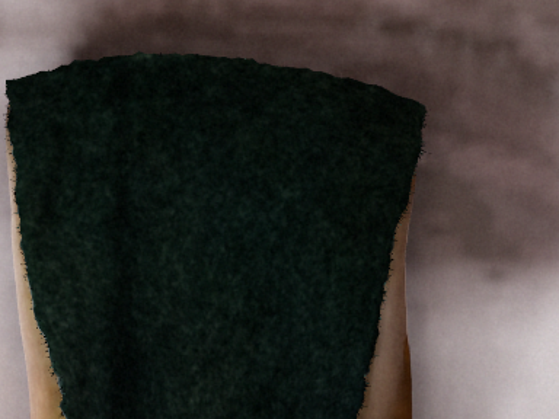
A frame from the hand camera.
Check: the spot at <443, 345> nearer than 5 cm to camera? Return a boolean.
False
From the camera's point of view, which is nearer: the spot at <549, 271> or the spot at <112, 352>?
The spot at <112, 352>
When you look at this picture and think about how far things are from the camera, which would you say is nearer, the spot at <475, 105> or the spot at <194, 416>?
The spot at <194, 416>
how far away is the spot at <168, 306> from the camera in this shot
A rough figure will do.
8 cm
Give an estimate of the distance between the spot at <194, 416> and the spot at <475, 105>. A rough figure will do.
7 cm
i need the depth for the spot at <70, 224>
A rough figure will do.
8 cm
